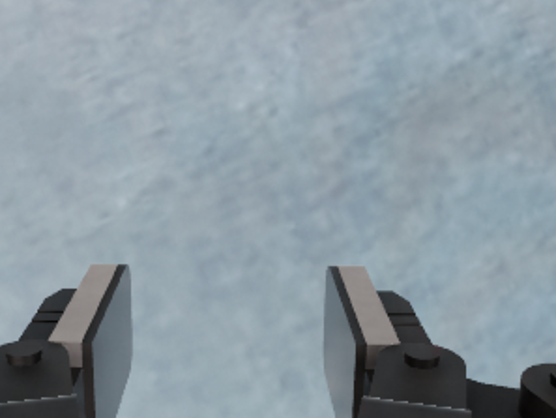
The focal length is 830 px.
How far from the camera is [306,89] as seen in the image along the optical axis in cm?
27.1

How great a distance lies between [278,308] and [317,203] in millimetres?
37

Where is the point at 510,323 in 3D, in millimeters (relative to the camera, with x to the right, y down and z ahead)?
(78, 39, 284)

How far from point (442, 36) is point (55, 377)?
0.201m

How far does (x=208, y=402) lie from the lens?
0.278 m

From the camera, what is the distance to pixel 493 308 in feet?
0.929

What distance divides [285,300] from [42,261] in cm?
8.1

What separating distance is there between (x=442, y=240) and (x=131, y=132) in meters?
0.109

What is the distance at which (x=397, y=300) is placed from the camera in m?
0.149

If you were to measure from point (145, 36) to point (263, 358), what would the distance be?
4.45 inches

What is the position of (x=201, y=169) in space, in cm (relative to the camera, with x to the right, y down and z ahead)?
(-2.5, -1.3, 27.0)

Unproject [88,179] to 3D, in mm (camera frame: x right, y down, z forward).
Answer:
(-62, -10, 268)

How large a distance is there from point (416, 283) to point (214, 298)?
0.223 feet

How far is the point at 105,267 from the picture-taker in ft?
0.493

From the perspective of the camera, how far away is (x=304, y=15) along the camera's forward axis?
26.9 centimetres

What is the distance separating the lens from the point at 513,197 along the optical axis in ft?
0.919

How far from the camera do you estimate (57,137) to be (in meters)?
0.266

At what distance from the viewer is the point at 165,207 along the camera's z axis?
271 millimetres
